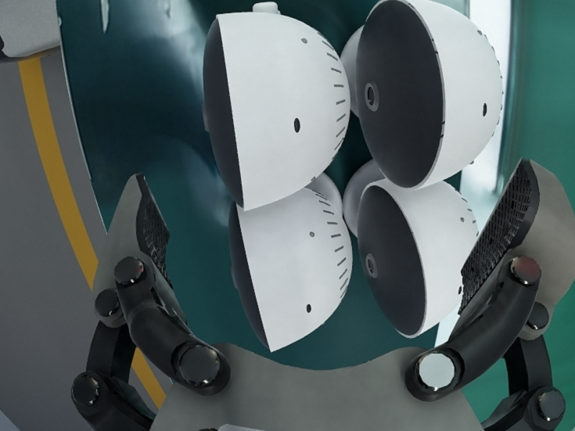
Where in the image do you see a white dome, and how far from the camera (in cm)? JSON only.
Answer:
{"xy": [264, 128], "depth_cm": 16.5}

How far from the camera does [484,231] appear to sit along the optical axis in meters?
0.11

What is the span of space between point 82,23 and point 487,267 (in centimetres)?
33.7

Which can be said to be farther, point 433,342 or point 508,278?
point 433,342

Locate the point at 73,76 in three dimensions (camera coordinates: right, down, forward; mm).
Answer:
(-192, -121, 283)

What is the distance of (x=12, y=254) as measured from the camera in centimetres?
133.7

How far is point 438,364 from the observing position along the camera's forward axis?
61 mm

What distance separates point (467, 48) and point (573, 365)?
2.059ft

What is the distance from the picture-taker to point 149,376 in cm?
166.5

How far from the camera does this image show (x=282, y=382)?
2.70 inches

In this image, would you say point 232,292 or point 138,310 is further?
point 232,292

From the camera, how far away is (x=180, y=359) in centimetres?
6.6

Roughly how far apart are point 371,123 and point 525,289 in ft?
0.53

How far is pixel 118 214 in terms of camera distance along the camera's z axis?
0.11 m

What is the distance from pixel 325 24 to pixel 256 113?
0.494 ft

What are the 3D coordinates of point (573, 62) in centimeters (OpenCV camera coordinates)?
(26.6, -14.6, 26.0)

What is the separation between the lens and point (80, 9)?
25.5 cm

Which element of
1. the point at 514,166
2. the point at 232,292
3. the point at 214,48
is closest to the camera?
the point at 214,48
